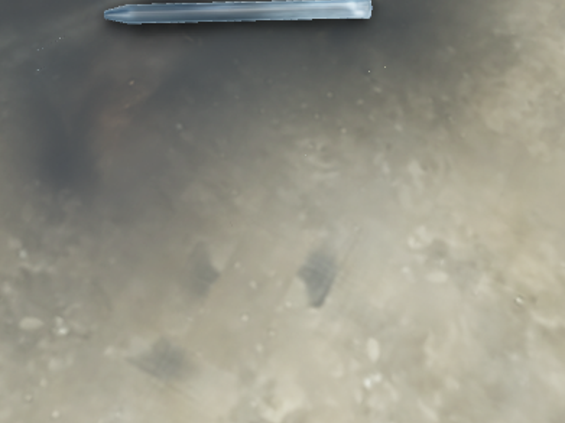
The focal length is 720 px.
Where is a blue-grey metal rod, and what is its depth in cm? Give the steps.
Location: (320, 10)
Opposite edges: (104, 14), (371, 8)
Size in the image = sqrt((371 - 104)^2 + (14 - 8)^2) = 267 px
Real size ≈ 21.5 cm
Distance = focal length * real size / size in the image = 720 * 21.5 / 267 = 58.0 cm
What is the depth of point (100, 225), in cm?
52.4
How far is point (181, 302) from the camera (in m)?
0.507
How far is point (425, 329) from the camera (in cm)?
50.6
